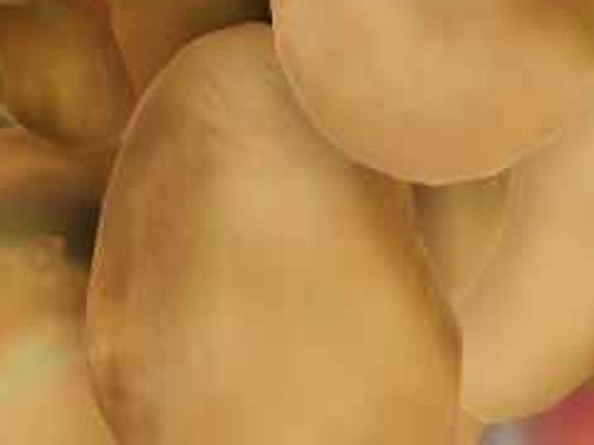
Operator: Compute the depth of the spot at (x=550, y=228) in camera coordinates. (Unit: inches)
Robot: 7.1 inches
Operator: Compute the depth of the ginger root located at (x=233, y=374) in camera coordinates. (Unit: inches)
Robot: 5.4 inches
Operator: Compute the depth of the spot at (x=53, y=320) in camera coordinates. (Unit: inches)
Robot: 6.0 inches
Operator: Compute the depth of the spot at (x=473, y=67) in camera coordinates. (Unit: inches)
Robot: 4.9 inches
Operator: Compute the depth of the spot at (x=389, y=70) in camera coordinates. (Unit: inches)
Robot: 4.9 inches
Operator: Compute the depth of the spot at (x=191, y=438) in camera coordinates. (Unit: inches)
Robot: 5.5 inches
